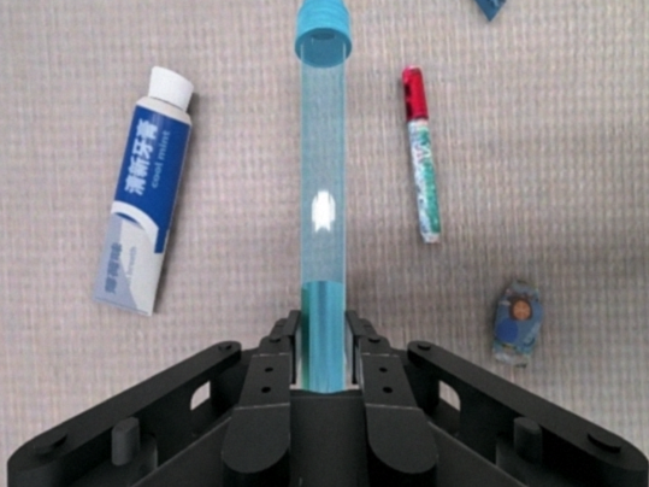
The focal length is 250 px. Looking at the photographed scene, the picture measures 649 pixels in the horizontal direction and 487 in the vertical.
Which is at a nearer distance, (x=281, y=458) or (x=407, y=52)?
(x=281, y=458)

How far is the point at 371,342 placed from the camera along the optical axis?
10.3 cm

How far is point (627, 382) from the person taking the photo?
0.23m

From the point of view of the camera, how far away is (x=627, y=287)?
0.22 m

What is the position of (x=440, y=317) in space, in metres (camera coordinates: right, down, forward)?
(0.100, 0.063, 0.221)

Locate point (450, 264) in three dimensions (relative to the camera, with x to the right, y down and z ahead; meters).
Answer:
(0.109, 0.017, 0.219)

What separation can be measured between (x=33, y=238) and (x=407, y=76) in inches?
13.77

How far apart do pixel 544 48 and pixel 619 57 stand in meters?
0.06

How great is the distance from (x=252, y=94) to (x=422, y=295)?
0.753 ft

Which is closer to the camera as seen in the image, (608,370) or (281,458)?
(281,458)

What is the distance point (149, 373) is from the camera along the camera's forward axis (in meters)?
0.22

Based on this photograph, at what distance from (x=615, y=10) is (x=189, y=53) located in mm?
372

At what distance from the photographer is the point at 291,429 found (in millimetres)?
61

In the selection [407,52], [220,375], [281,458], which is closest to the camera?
[281,458]

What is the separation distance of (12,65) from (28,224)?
5.55 inches

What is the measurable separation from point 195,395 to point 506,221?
1.017ft

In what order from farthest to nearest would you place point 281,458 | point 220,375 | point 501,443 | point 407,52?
point 407,52 → point 220,375 → point 501,443 → point 281,458

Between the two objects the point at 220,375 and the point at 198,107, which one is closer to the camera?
the point at 220,375

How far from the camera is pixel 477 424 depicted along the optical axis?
0.07 meters

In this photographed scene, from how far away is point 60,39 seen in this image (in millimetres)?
206

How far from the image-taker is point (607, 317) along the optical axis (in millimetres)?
223

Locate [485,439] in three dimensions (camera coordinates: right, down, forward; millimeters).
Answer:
(45, 54, 74)

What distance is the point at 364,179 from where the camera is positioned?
215mm
